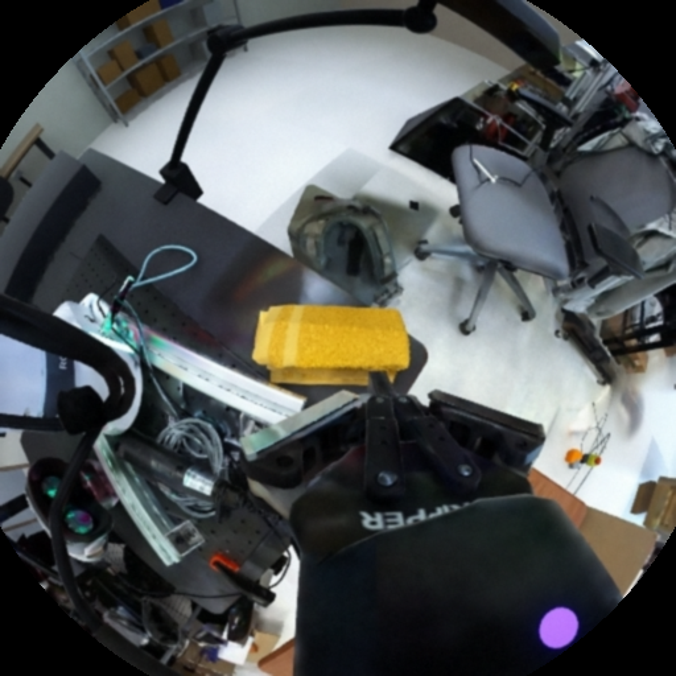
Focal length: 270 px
Operator: What distance is the yellow towel located at [342, 345] from the camera at? Roughly is fine.
Robot: The range from the camera to the yellow towel located at [342, 345] is 28 cm.
Operator: What distance is the spot at pixel [534, 211] from the camera at? Roughly is fine.
Robot: The range from the camera to the spot at pixel [534, 211] is 58 cm.
Operator: What distance is the grey cable located at [217, 460] from the camera at? Roughly is fine.
Robot: The range from the camera to the grey cable located at [217, 460] is 27 cm.
Operator: What distance is the green rucksack located at [369, 256] from the camera at? Roughly is fine.
Robot: The range from the camera to the green rucksack located at [369, 256] is 73 cm.
Operator: What distance is the spot at pixel [140, 262] from the camera at? Roughly is fine.
Robot: The range from the camera to the spot at pixel [140, 262] is 37 cm.
